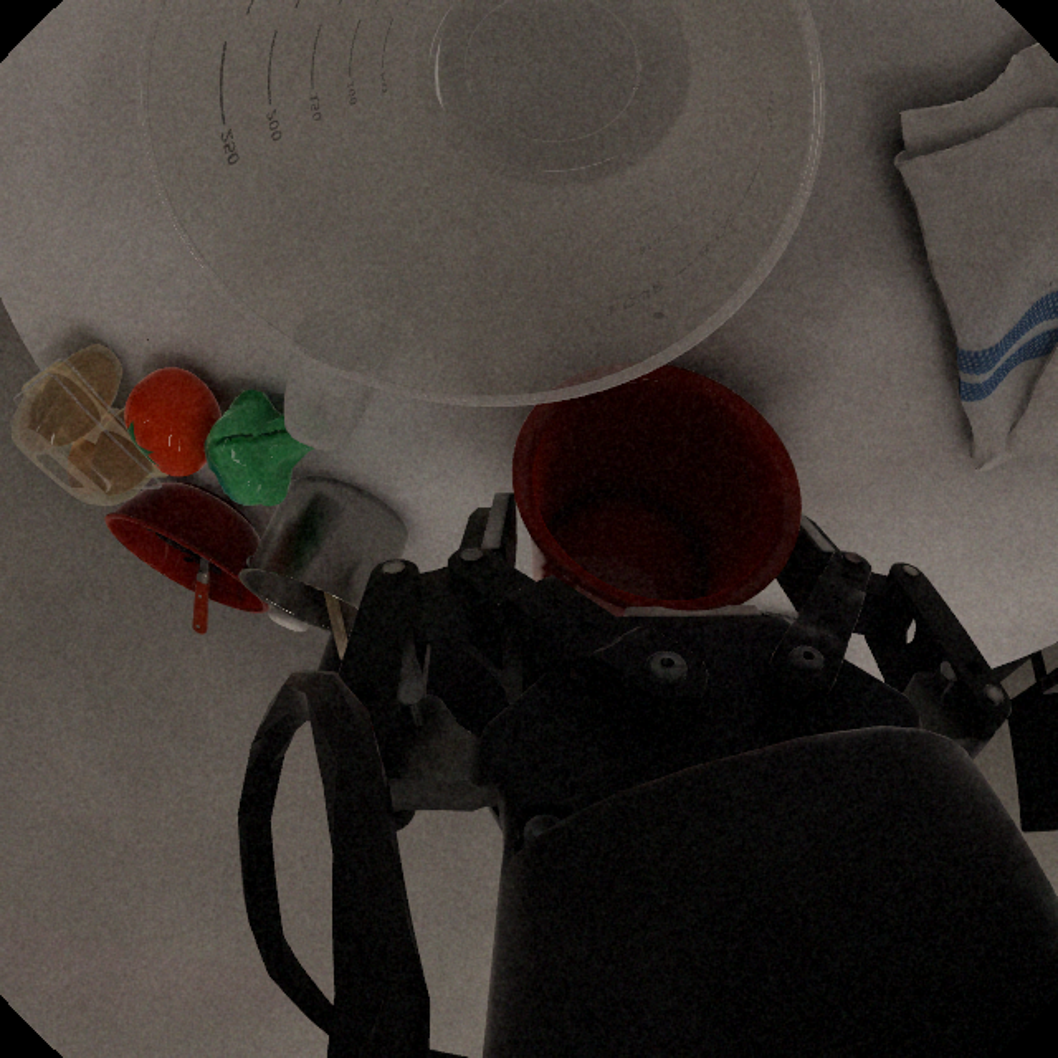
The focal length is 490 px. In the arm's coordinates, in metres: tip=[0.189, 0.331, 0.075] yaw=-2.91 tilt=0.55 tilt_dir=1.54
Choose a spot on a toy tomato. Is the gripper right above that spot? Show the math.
Toy tomato: at (176, 405)
Spot straight below the gripper: (644, 435)
Error right in the picture ≈ -0.211 m
Error up in the picture ≈ 0.021 m
Picture right, in the arm's axes = (cos(yaw), sin(yaw)) = (cos(-2.91), sin(-2.91)) = (-0.973, -0.230)
Picture up, in the arm's axes = (-sin(yaw), cos(yaw)) = (0.230, -0.973)
Move = error right × picture right + error up × picture up = -0.211 × (-0.973, -0.230) + 0.021 × (0.230, -0.973) = (0.210, 0.028) m
New position = tip + move = (0.189, 0.331) + (0.210, 0.028) = (0.399, 0.359) m
Length of the move = √(0.210² + 0.028²) = 0.212 m
Lined up (within 0.02 m)? 0.212 ≥ 0.02, so no
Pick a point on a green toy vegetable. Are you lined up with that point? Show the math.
Green toy vegetable: at (245, 475)
Spot straight below the gripper: (644, 435)
Error right in the picture ≈ -0.171 m
Error up in the picture ≈ -0.008 m
Picture right, in the arm's axes = (cos(yaw), sin(yaw)) = (cos(-2.91), sin(-2.91)) = (-0.973, -0.230)
Picture up, in the arm's axes = (-sin(yaw), cos(yaw)) = (0.230, -0.973)
Move = error right × picture right + error up × picture up = -0.171 × (-0.973, -0.230) + (-0.008) × (0.230, -0.973) = (0.165, 0.047) m
New position = tip + move = (0.189, 0.331) + (0.165, 0.047) = (0.354, 0.378) m
Length of the move = √(0.165² + 0.047²) = 0.172 m
Lined up (within 0.02 m)? 0.172 ≥ 0.02, so no
